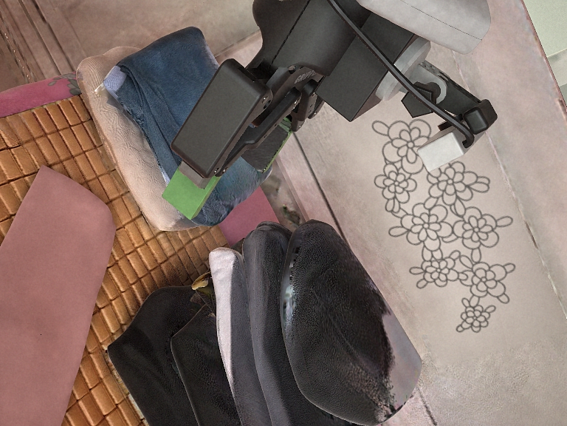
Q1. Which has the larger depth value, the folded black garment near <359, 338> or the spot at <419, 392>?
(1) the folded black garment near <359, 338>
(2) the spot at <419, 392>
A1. (2)

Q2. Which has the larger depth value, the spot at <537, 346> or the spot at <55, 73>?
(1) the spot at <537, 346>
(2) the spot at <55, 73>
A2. (2)

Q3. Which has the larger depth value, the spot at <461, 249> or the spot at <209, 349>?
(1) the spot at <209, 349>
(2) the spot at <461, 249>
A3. (2)

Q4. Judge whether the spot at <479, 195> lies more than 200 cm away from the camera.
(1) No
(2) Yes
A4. (1)

